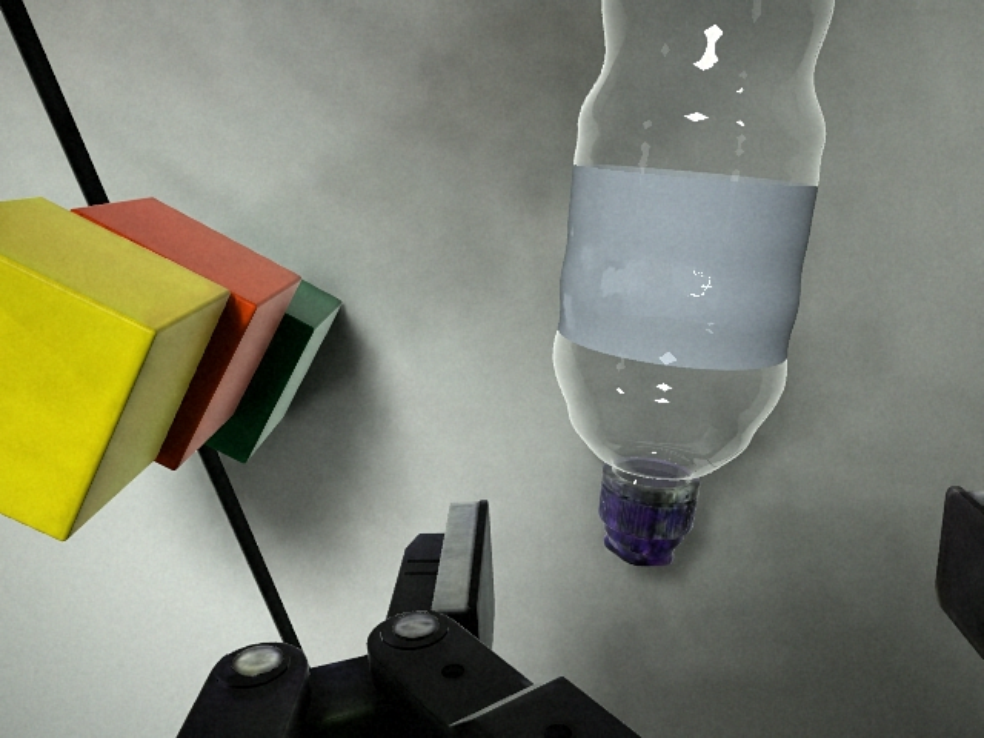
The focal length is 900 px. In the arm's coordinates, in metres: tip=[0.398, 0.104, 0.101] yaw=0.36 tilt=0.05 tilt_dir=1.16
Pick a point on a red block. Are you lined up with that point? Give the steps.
Red block: pixel (269, 291)
Where the gripper would land: (631, 387)
Error right in the picture ≈ -0.097 m
Error up in the picture ≈ 0.033 m
Picture right, in the arm's axes = (cos(yaw), sin(yaw)) = (cos(0.36), sin(0.36)) = (0.936, 0.352)
Picture up, in the arm's axes = (-sin(yaw), cos(yaw)) = (-0.352, 0.936)
Move = error right · picture right + error up · picture up = -0.097 · (0.936, 0.352) + 0.033 · (-0.352, 0.936) = (-0.102, -0.003) m
New position = tip + move = (0.398, 0.104) + (-0.102, -0.003) = (0.296, 0.101) m
Distance to move = √((-0.102)² + (-0.003)²) = 0.102 m
Lined up (within 0.02 m)? 0.102 ≥ 0.02, so no
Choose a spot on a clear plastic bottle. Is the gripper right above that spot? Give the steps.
Clear plastic bottle: pixel (655, 119)
Where the gripper would land: (631, 387)
Error right in the picture ≈ 0.007 m
Error up in the picture ≈ 0.072 m
Picture right, in the arm's axes = (cos(yaw), sin(yaw)) = (cos(0.36), sin(0.36)) = (0.936, 0.352)
Picture up, in the arm's axes = (-sin(yaw), cos(yaw)) = (-0.352, 0.936)
Move = error right · picture right + error up · picture up = 0.007 · (0.936, 0.352) + 0.072 · (-0.352, 0.936) = (-0.019, 0.070) m
New position = tip + move = (0.398, 0.104) + (-0.019, 0.070) = (0.379, 0.174) m
Distance to move = √((-0.019)² + 0.070²) = 0.073 m
Lined up (within 0.02 m)? 0.073 ≥ 0.02, so no
